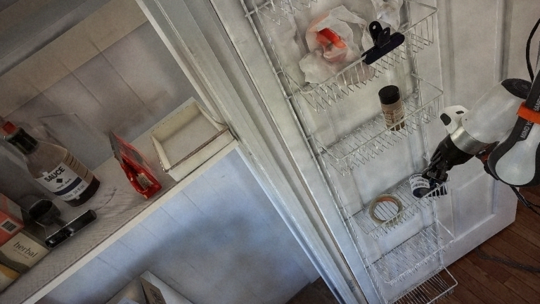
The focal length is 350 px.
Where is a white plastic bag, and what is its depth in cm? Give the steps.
Pixel: (332, 34)
Edges: (299, 62), (365, 20)
Span in pixels = √((365 - 299)² + (62 - 20)²) = 78 px
True span ≈ 14.6 cm
Depth = focal length · true span / span in pixels = 350 · 14.6 / 78 = 65.5 cm
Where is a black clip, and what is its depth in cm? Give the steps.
Pixel: (389, 42)
Edges: (371, 63), (389, 27)
Span in pixels = √((389 - 371)² + (63 - 27)²) = 40 px
True span ≈ 6.8 cm
Depth = focal length · true span / span in pixels = 350 · 6.8 / 40 = 59.5 cm
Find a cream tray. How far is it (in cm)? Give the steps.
Pixel: (175, 171)
Edges: (159, 160), (214, 119)
Span in pixels = √((214 - 159)² + (160 - 119)²) = 69 px
True span ≈ 15.7 cm
Depth = focal length · true span / span in pixels = 350 · 15.7 / 69 = 79.6 cm
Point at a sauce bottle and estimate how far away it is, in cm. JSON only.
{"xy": [74, 177], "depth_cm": 83.8}
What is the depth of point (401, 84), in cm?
86.0
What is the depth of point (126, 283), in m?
1.195
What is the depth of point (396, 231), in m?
1.230
